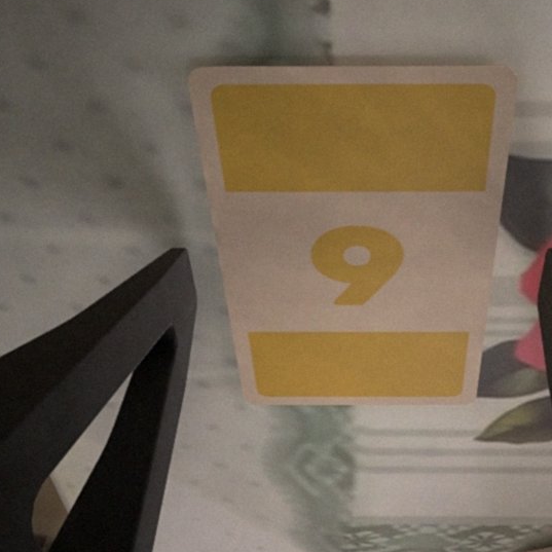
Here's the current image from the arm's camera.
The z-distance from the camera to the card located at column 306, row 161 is 4.8 inches.
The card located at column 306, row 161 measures 2.1 inches across.
